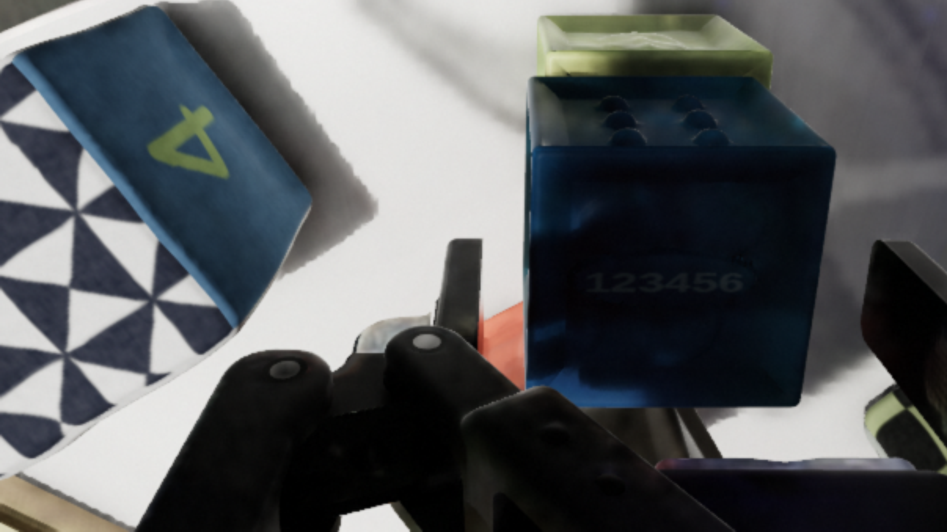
alignment offset from the gripper axis to pixel (869, 433) = right: 8.9 cm; down: 10.2 cm
depth reading for pixel (928, 160) = 26.0 cm
pixel (869, 433) ahead of fingertips along the tool axis = 7.9 cm
pixel (928, 160) lateral displacement from the fingertips = right: 9.9 cm
